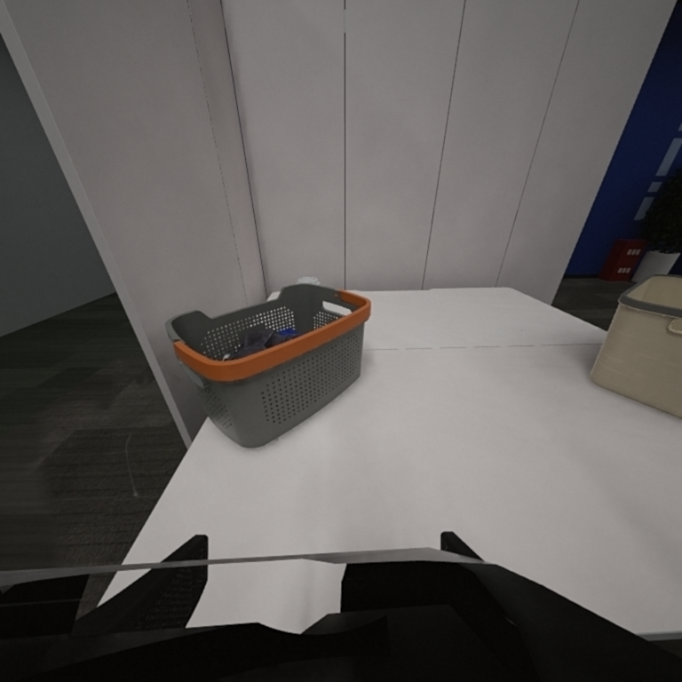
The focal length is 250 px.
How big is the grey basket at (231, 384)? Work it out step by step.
Actual span ≈ 33.5 cm
Edge pixels: (194, 386), (363, 343)
Apparent span = √((363 - 194)² + (386 - 343)²) = 174 px
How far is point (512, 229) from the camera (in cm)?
124.7
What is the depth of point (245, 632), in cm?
1.2
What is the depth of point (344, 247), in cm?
125.7
